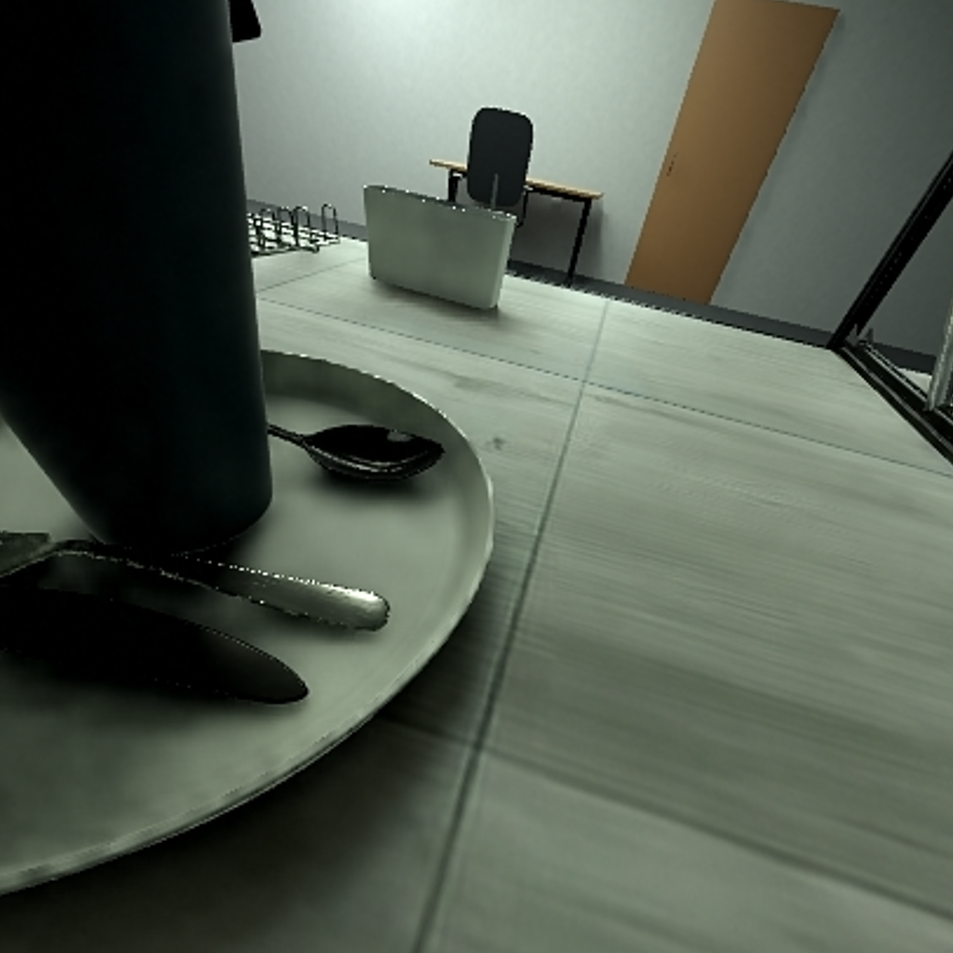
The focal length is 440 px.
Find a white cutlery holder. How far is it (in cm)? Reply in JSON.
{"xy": [418, 252], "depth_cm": 45.4}
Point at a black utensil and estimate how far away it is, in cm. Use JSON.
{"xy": [146, 639], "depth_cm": 12.9}
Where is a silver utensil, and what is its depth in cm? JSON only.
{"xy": [282, 595], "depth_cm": 14.9}
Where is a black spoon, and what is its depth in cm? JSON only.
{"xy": [388, 447], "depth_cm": 22.7}
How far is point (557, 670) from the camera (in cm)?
15.5
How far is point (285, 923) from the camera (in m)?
0.097
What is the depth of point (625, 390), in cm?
35.8
